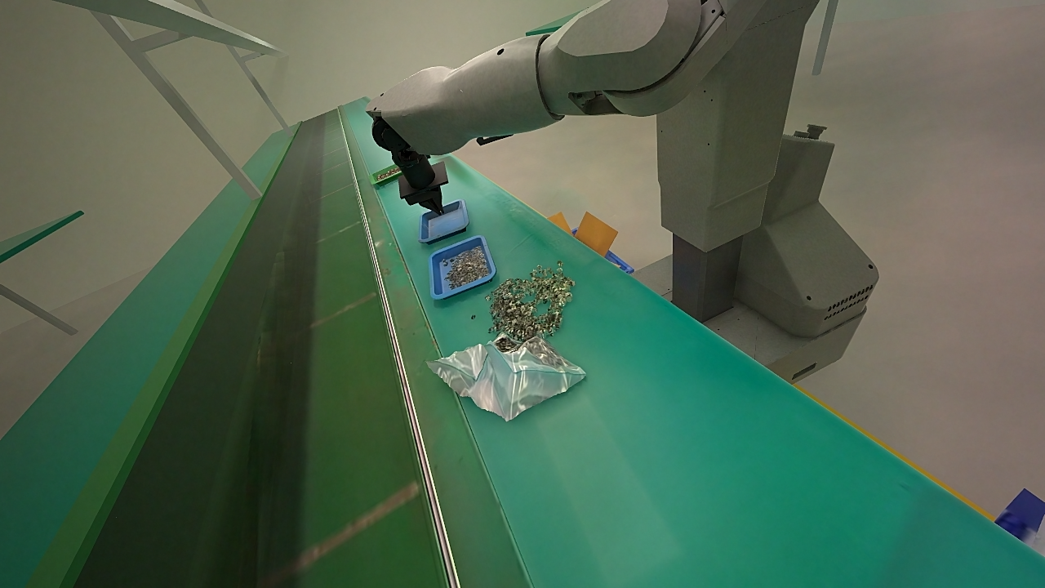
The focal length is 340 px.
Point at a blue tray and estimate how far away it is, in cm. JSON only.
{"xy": [446, 229], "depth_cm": 77.6}
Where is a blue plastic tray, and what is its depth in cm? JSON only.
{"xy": [438, 282], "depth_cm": 60.8}
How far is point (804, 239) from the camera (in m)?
0.851
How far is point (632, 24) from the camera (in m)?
0.322
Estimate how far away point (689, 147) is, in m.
0.692
